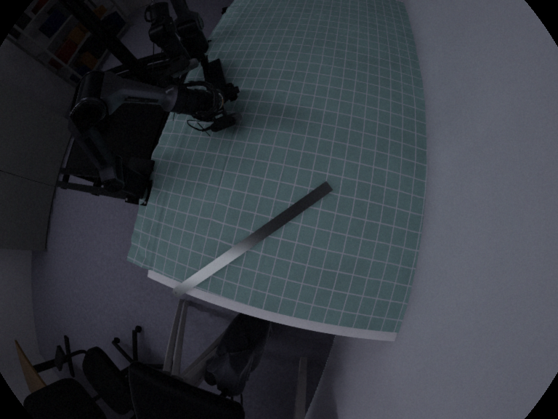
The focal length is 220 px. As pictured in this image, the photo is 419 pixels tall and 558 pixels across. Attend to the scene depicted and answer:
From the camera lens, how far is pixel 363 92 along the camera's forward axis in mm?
585

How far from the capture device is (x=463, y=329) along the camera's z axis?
0.795 feet

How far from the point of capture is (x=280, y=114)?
1.987 feet

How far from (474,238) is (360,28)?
2.731 feet

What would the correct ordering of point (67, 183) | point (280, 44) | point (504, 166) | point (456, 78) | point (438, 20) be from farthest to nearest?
1. point (67, 183)
2. point (280, 44)
3. point (438, 20)
4. point (456, 78)
5. point (504, 166)

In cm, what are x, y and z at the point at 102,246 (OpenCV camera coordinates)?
(-152.0, 31.6, 148.1)

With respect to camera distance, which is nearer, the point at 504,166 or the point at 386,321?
the point at 504,166

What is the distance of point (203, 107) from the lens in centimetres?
41.0

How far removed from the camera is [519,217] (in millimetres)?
182

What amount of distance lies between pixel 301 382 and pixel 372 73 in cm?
137.3

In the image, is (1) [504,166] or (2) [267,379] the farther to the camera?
(2) [267,379]

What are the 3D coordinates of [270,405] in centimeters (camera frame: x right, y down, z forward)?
(-5.9, 137.6, 113.7)

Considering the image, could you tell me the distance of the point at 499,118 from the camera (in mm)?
224

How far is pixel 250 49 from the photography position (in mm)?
665

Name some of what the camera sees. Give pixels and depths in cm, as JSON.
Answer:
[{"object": "bag", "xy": [246, 329], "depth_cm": 89.0}, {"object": "ruler", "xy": [295, 212], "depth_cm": 55.7}]

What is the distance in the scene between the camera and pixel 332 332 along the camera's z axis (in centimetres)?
50.3

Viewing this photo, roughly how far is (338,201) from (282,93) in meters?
0.369

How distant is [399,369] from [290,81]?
86.4 cm
